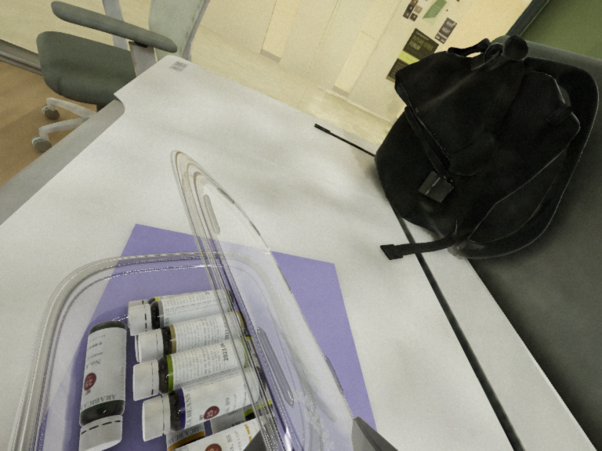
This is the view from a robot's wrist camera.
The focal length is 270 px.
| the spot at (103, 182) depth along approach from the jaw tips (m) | 0.249 |
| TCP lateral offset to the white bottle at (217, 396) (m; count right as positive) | -0.061 |
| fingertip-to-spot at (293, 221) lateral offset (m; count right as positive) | -0.017 |
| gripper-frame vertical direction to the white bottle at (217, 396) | down |
